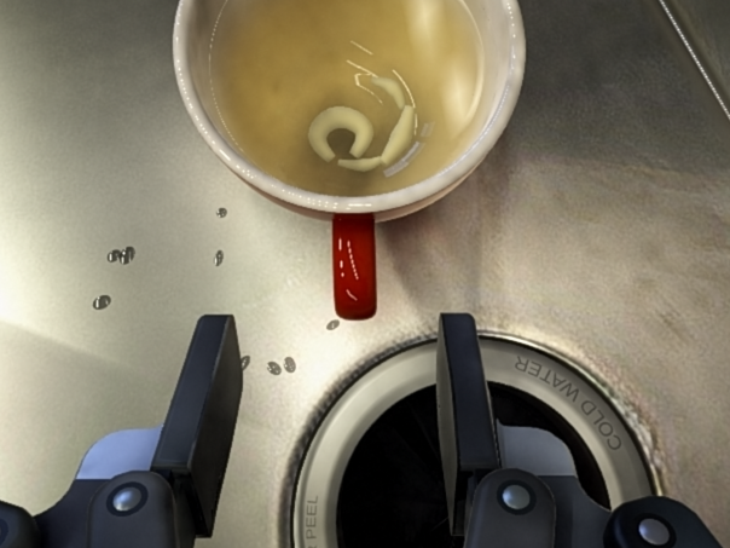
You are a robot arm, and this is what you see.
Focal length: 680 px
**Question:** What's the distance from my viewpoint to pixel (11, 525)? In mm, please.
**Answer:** 98

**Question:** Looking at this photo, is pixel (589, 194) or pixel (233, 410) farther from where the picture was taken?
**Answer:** pixel (589, 194)

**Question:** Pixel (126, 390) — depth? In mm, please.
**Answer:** 226

